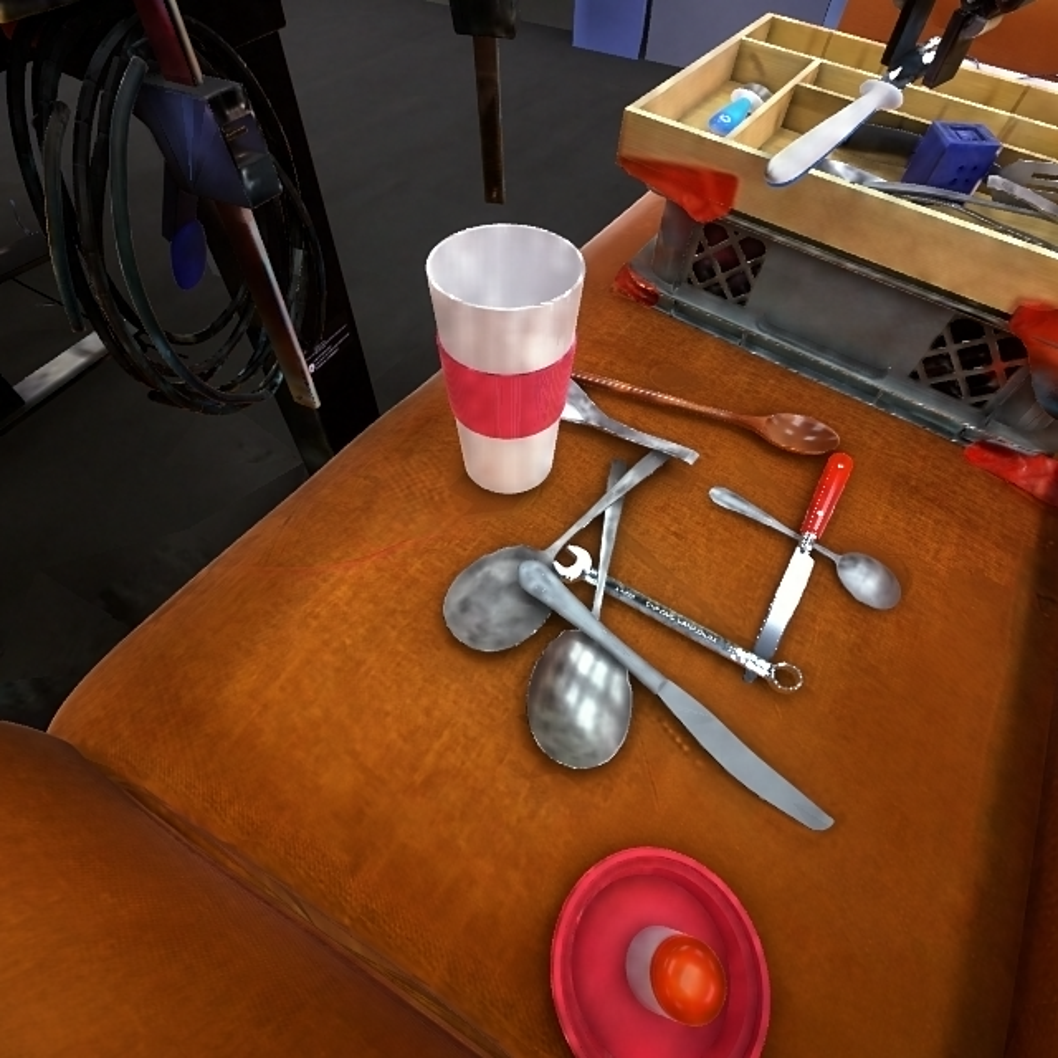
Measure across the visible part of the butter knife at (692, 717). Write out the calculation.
True span ≈ 22.2 cm
Edge pixels: (519, 564), (819, 830)
Span in pixels = sqrt((819 - 519)^2 + (830 - 564)^2) = 401 px
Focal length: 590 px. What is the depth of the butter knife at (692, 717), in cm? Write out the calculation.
Distance = focal length * true span / span in pixels = 590 * 22.2 / 401 = 32.7 cm
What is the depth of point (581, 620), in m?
0.360
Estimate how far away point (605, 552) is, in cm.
39.7
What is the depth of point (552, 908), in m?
0.294
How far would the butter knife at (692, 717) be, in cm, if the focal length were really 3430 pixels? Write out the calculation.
Distance = focal length * true span / span in pixels = 3430 * 22.2 / 401 = 189.9 cm
